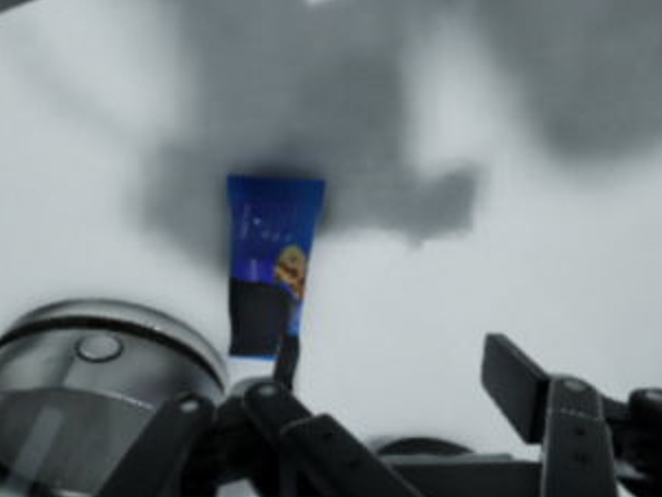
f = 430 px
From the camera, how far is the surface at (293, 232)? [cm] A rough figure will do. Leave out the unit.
23

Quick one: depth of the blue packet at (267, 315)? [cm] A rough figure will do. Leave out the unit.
26

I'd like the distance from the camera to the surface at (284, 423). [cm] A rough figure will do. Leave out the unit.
10

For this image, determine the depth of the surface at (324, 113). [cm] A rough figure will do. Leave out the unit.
21

